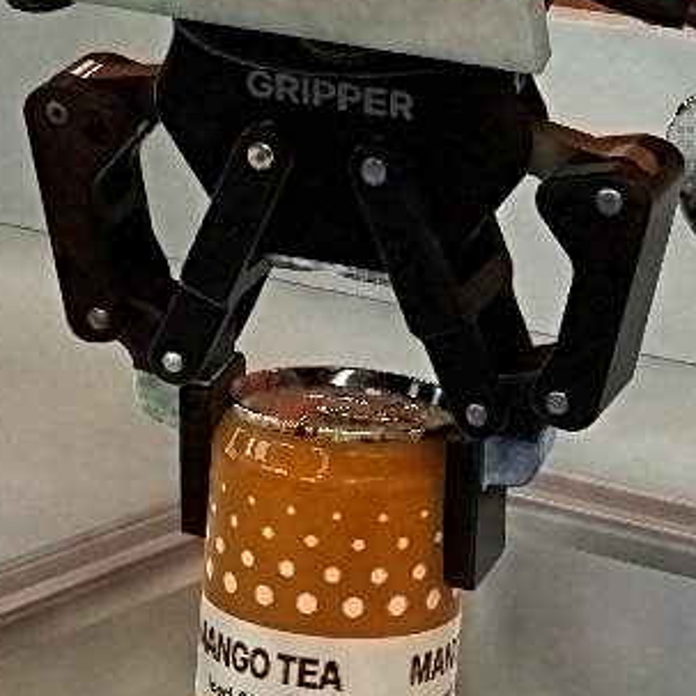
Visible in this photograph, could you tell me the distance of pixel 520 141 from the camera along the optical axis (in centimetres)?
69.2

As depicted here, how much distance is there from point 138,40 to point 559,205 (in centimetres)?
49.6

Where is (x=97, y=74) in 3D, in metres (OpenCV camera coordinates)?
(-0.054, -0.059, 0.733)

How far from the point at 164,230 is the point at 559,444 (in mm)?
247

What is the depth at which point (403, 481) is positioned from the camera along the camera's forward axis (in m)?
0.72

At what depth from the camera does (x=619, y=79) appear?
1059 millimetres

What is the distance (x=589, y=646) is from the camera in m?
0.91

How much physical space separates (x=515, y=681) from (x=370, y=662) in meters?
0.20

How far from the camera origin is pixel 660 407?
40.04 inches

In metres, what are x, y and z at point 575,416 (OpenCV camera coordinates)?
(0.047, 0.014, 0.705)

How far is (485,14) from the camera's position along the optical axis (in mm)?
581

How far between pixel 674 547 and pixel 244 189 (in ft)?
0.73

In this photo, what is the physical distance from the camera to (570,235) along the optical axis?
0.69 m

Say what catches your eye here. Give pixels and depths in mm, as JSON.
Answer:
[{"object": "orange drink can", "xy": [368, 692], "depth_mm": 731}]

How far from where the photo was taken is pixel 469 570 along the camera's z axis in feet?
2.40
